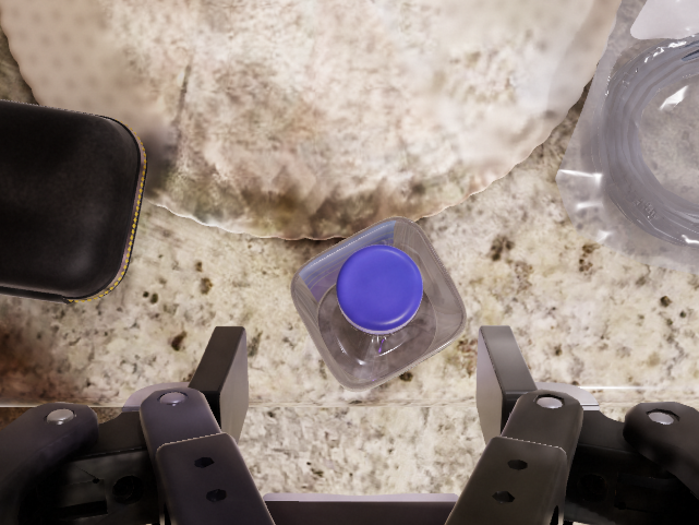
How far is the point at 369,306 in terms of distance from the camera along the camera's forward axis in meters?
0.266

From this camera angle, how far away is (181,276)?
45.3 cm

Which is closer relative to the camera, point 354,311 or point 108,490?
point 108,490

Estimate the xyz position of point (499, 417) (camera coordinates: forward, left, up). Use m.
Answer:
(0.153, -0.030, -0.030)

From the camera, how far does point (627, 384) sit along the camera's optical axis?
437 millimetres

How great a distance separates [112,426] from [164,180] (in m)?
0.327

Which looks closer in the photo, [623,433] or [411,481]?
[623,433]

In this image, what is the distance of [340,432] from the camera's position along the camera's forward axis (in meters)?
0.551

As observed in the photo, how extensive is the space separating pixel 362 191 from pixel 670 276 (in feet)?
0.601

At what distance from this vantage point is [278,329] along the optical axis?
44.7 centimetres

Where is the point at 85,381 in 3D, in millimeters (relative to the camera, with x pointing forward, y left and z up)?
(446, 149, -67)

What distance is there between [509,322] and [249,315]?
0.149 meters

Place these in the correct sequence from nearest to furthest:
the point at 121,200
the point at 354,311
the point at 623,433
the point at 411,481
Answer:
1. the point at 623,433
2. the point at 354,311
3. the point at 121,200
4. the point at 411,481

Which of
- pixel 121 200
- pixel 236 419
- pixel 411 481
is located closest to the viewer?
pixel 236 419

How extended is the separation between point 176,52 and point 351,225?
0.148m

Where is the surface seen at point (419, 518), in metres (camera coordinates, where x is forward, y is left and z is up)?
(0.111, -0.010, -0.036)

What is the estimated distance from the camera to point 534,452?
116 millimetres

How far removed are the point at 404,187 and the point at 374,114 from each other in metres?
0.047

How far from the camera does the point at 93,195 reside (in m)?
0.399

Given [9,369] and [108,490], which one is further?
[9,369]

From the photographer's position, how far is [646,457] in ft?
0.434

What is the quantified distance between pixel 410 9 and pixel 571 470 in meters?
0.379

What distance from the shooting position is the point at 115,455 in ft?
0.446
